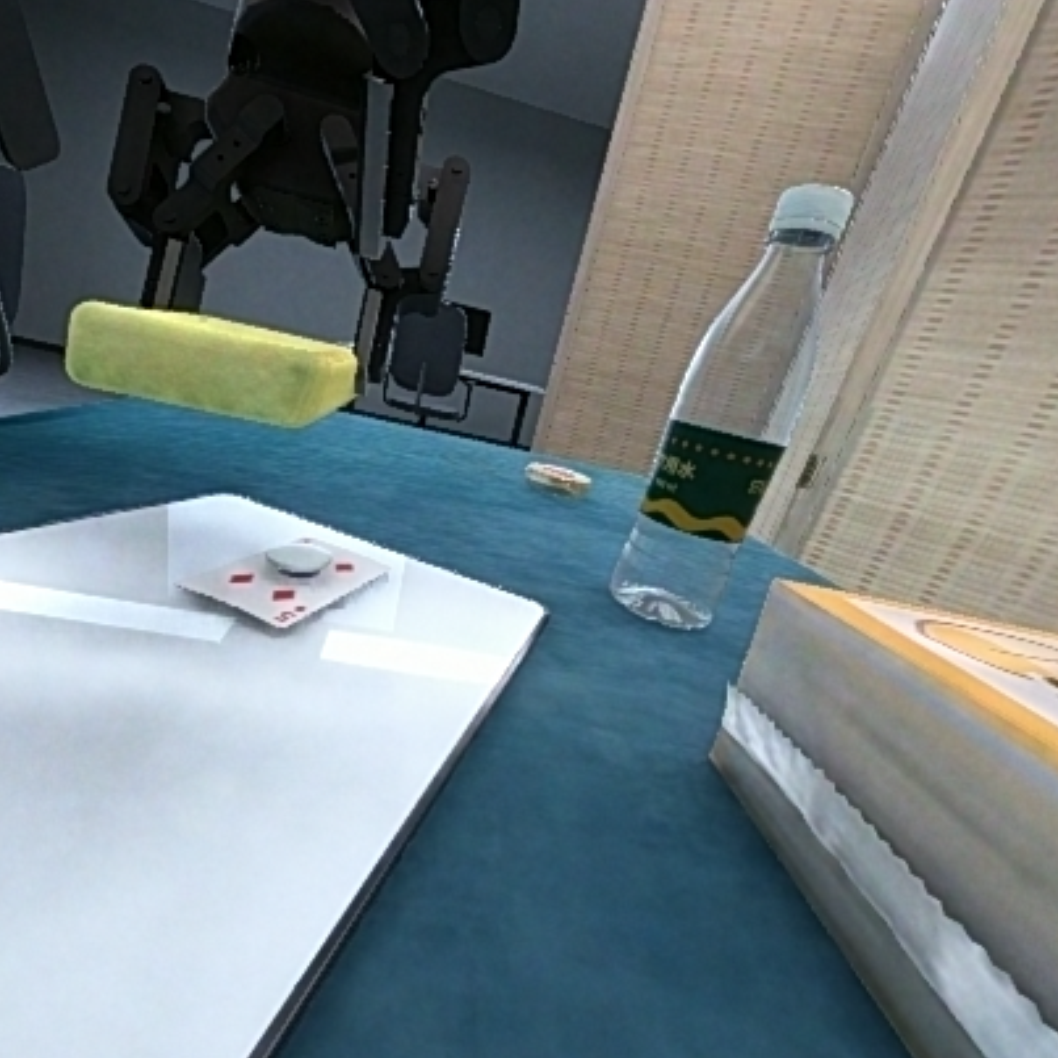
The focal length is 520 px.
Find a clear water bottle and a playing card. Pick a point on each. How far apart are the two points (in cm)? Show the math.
Clear water bottle: at (710, 494), depth: about 26.8 cm
Playing card: at (297, 602), depth: about 21.3 cm
Gap across the image: about 20.2 cm
Depth gap = 26.8 - 21.3 = 5.5 cm
Distance = sqrt(gap across the image^2 + depth gap^2) = sqrt(20.2^2 + 5.5^2) = 20.9 cm
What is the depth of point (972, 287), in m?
0.612
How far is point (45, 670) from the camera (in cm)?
15.3
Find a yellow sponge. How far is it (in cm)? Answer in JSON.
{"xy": [161, 368], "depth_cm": 15.0}
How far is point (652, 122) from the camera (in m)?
1.063
